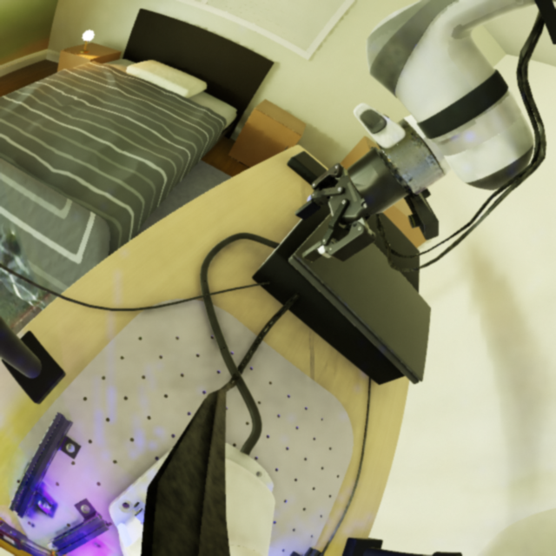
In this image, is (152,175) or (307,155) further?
(152,175)

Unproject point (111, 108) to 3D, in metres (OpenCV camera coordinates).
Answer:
(-1.039, -1.060, 1.261)

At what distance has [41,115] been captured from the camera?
0.94 m

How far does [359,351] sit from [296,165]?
575mm

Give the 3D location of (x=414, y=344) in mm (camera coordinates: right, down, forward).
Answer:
(269, 131, 483)

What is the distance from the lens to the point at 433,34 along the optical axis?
0.12 meters

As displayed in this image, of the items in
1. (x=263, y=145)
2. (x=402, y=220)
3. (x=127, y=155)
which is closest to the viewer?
(x=127, y=155)

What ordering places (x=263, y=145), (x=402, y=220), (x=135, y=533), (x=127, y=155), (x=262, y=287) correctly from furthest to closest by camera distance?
(x=263, y=145), (x=402, y=220), (x=127, y=155), (x=262, y=287), (x=135, y=533)

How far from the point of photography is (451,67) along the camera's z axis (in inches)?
5.09

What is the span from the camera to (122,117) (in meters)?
1.25

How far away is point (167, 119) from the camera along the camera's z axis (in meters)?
1.45

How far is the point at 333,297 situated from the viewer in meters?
0.44

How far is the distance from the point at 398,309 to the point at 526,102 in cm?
44.4

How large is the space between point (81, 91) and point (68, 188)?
101.6cm

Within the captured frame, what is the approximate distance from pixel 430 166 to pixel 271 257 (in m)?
0.28

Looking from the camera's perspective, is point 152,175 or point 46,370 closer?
point 46,370

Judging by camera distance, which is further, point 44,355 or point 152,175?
point 152,175

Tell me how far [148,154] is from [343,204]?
4.175 ft

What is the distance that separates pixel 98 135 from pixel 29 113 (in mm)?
555

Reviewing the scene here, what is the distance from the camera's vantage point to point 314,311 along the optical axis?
1.578 ft

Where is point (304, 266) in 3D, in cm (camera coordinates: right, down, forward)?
(4.2, -1.9, 43.5)

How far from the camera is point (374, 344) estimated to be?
447mm

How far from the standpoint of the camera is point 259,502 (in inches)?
8.45
